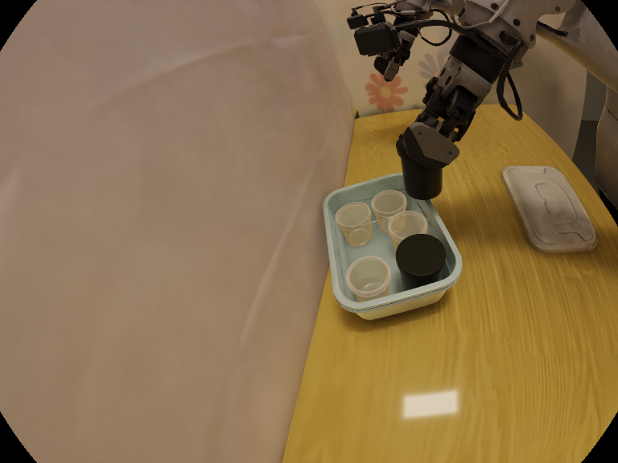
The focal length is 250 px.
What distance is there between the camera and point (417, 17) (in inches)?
12.35

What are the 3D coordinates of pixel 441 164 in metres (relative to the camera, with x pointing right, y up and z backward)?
(0.146, 0.074, -0.239)

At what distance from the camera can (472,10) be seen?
0.393ft

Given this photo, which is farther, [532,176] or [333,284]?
[532,176]

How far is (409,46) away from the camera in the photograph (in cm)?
36.7

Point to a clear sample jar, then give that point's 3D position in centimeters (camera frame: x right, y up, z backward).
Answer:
(387, 208), at (12.0, 3.5, -36.3)

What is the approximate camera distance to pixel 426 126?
0.208 metres

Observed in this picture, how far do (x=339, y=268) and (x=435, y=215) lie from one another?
0.483 ft

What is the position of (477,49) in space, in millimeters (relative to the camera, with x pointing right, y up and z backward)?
(154, 167, -143)

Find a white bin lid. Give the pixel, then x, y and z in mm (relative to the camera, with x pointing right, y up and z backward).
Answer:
(538, 210), at (403, 37, -298)

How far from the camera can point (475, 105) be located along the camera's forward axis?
181 millimetres

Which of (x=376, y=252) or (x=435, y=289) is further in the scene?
(x=376, y=252)

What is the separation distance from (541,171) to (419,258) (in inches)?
15.84

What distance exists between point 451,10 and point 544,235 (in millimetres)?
354

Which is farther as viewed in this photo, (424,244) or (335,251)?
(335,251)

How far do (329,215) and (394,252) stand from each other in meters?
0.119

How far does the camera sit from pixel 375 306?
250 millimetres

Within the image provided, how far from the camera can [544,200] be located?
0.302 meters

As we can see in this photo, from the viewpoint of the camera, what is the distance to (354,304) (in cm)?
25.7
